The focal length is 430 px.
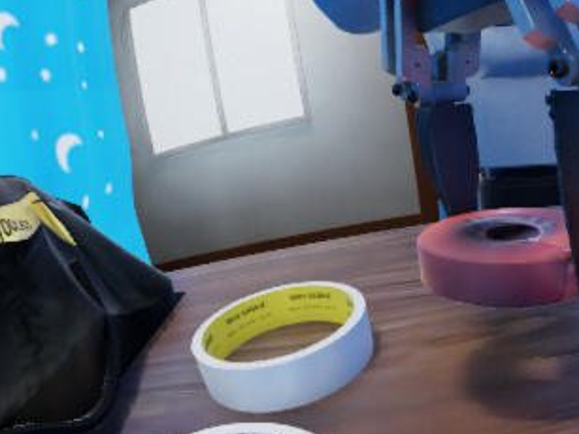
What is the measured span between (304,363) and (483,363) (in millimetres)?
82

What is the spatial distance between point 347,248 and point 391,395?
23.1 cm

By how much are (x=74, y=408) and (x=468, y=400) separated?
0.632ft

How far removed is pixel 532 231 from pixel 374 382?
9.9 cm

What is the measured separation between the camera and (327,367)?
0.595 ft

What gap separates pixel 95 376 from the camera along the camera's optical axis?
0.715 feet

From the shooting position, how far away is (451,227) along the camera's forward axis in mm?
152

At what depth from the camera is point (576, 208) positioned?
0.309ft

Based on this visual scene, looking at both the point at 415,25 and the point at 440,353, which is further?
the point at 440,353

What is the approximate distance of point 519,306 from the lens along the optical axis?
4.25 inches

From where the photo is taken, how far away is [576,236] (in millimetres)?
98

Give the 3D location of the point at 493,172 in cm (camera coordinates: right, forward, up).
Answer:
(27.8, 55.4, 6.9)

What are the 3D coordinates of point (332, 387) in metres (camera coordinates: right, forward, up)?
(0.018, 0.184, -0.077)

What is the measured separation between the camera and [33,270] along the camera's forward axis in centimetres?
19.5

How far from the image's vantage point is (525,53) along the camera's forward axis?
0.441 m
